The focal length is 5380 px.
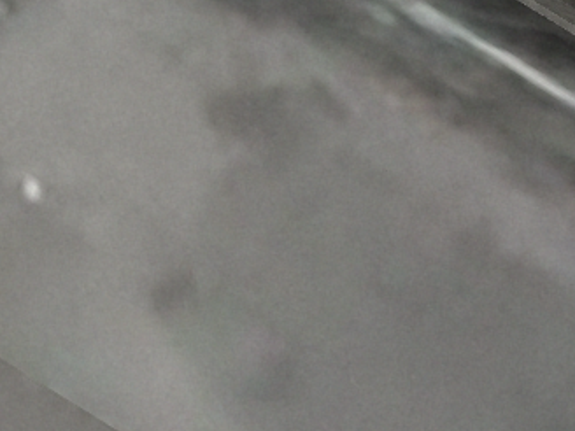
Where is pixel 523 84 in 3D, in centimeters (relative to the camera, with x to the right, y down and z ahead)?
(4.1, -2.3, 93.8)

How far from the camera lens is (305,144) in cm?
92.2

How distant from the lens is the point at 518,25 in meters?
0.95

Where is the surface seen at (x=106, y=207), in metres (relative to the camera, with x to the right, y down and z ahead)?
(-0.031, -0.001, 0.913)

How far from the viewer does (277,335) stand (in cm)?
90.6

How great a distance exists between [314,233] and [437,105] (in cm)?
3.4

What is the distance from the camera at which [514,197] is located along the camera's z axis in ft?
3.02

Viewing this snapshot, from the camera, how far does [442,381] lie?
2.972 ft

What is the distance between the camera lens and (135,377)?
90.1 cm

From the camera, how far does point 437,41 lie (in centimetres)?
93.9

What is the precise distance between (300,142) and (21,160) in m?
0.05

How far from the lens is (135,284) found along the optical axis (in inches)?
35.73

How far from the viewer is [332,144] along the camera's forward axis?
922 millimetres

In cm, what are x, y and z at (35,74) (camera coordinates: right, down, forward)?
(-4.3, -2.4, 92.2)

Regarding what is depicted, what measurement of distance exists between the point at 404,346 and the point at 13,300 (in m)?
0.07
